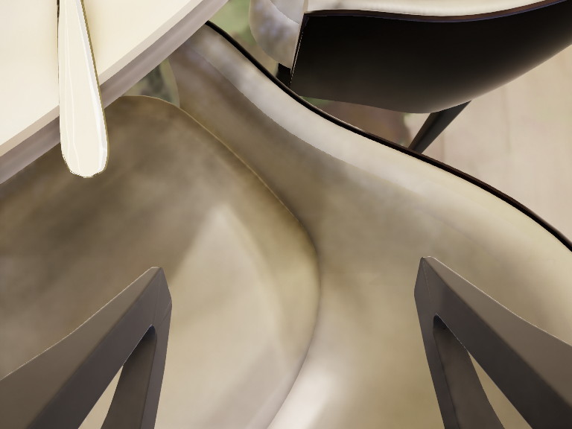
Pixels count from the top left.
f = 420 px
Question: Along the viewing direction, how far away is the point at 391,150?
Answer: 354 mm

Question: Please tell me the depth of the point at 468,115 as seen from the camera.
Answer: 1136 mm

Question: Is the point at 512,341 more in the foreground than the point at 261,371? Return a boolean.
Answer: True

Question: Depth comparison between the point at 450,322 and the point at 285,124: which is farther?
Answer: The point at 285,124

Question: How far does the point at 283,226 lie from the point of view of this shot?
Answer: 527 mm

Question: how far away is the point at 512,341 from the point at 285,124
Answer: 360 mm

